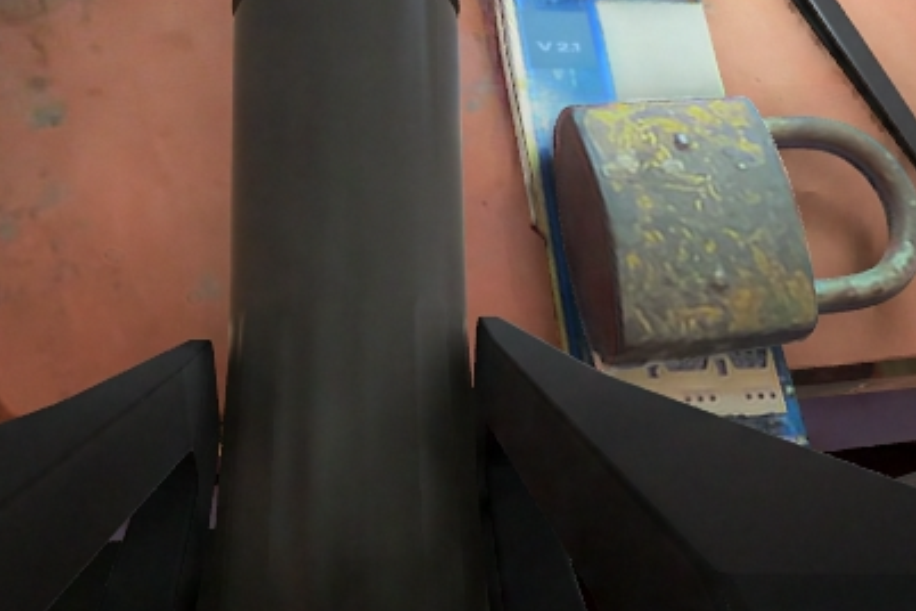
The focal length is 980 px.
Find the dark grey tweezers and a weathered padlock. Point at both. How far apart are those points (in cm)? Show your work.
Dark grey tweezers: at (848, 51), depth: about 22.5 cm
Weathered padlock: at (682, 185), depth: about 17.8 cm
Offset across the image: about 6.3 cm
Depth offset = 22.5 - 17.8 = 4.7 cm
Total distance = sqrt(offset across the image^2 + depth offset^2) = sqrt(6.3^2 + 4.7^2) = 7.9 cm
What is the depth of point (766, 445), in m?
0.06
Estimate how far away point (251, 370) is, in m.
0.11
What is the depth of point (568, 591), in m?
0.10
